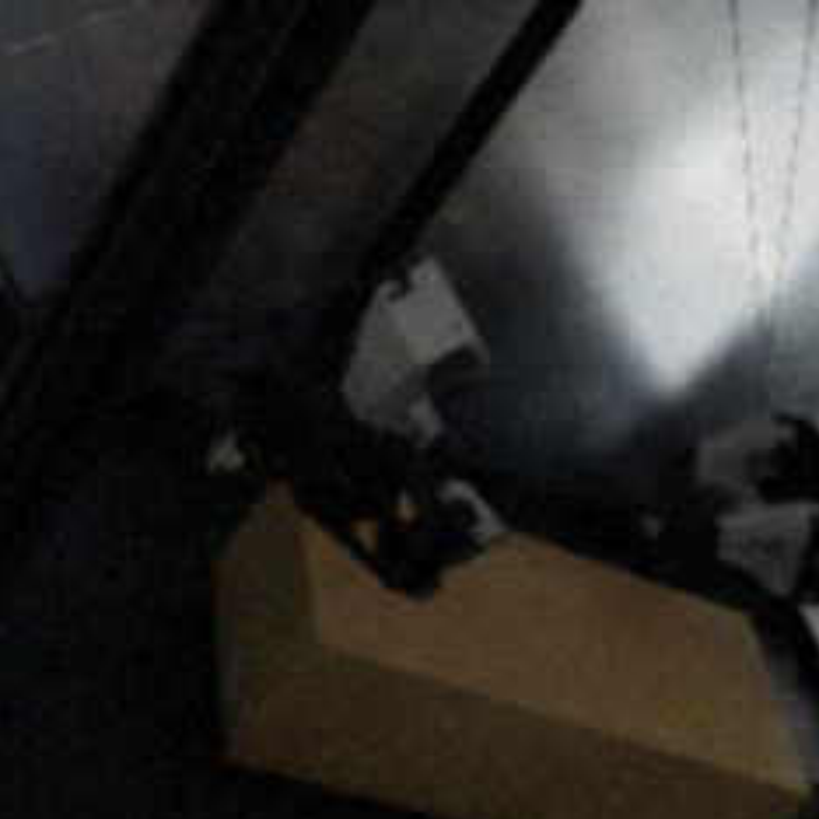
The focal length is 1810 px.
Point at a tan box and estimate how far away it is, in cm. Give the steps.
Location: (628, 722)
Edges: (213, 605), (797, 759)
Span in the image = sqrt((797 - 213)^2 + (759 - 605)^2) = 604 px
Actual span ≈ 45.2 cm
Distance from the camera = focal length * actual span / span in the image = 1810 * 45.2 / 604 = 135.5 cm
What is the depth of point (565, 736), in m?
1.26
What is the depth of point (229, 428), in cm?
87.5
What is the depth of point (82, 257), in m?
0.37
